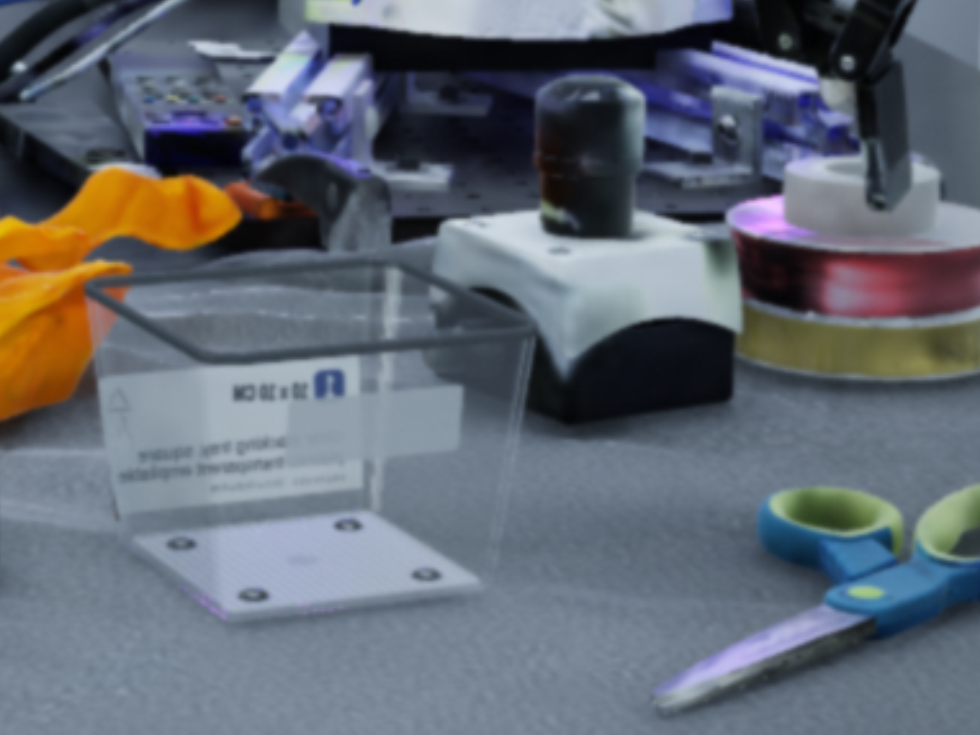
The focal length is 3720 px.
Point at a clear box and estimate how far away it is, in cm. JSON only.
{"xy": [225, 394], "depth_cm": 96.4}
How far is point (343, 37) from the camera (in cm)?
159.9
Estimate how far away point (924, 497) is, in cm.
113.3
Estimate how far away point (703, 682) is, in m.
0.94
